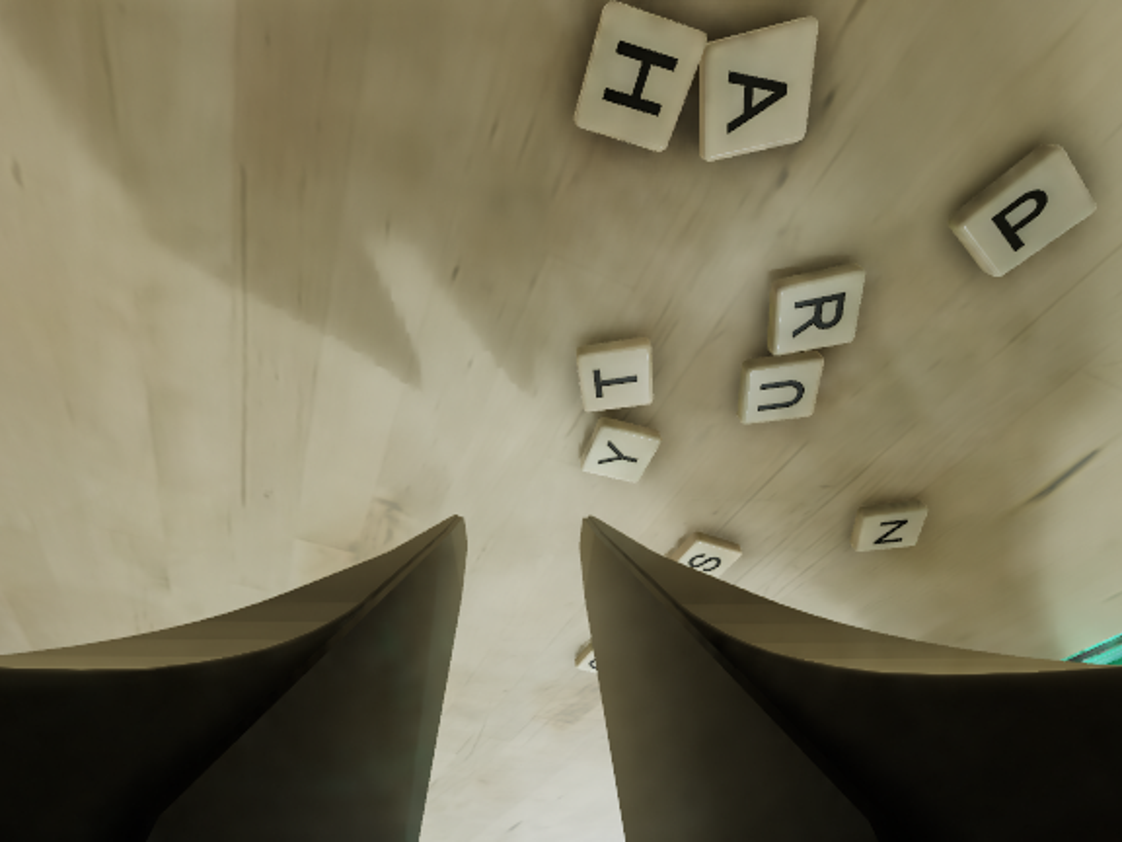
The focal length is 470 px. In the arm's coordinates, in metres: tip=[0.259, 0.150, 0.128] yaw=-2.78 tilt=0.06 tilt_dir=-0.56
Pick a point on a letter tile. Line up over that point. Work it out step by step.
Letter tile: pixel (737, 106)
Spot straight below the gripper: (528, 432)
Offset right in the image ≈ 0.039 m
Offset up in the image ≈ 0.083 m
Image right, in the arm's axes = (cos(yaw), sin(yaw)) = (cos(-2.78), sin(-2.78)) = (-0.935, -0.354)
Image up, in the arm's axes = (-sin(yaw), cos(yaw)) = (0.354, -0.935)
Move = offset right · image right + offset up · image up = 0.039 · (-0.935, -0.354) + 0.083 · (0.354, -0.935) = (-0.007, -0.091) m
New position = tip + move = (0.259, 0.150) + (-0.007, -0.091) = (0.252, 0.059) m
Length of the move = √((-0.007)² + (-0.091)²) = 0.091 m
Lined up already (within 0.02 m)? 0.091 ≥ 0.02, so no
